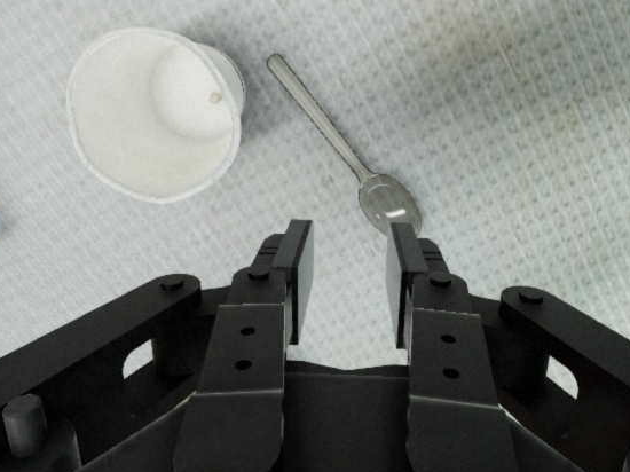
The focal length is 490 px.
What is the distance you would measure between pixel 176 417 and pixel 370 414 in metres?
0.028

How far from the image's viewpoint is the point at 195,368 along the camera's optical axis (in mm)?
112

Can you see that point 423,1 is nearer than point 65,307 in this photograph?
Yes

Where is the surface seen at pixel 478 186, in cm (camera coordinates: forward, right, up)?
(28.8, 9.7, 3.0)

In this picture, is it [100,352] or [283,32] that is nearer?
[100,352]

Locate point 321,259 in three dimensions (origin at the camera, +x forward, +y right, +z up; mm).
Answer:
(314, 4, -15)

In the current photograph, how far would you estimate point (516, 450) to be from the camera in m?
0.068

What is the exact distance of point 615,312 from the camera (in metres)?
0.311

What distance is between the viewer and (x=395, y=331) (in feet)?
0.423

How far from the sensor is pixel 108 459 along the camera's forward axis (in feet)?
0.222

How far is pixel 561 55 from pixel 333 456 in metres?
0.264

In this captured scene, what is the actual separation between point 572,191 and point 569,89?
0.060m

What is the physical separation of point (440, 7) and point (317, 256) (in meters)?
0.162

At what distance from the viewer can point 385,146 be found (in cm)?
28.4

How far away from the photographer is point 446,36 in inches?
10.19

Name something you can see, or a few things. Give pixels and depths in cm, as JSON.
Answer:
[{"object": "spoon", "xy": [375, 198], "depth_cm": 29.4}, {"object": "paper cup", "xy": [160, 99], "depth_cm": 27.9}]

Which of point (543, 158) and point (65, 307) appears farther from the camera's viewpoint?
point (65, 307)

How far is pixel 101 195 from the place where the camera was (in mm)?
310
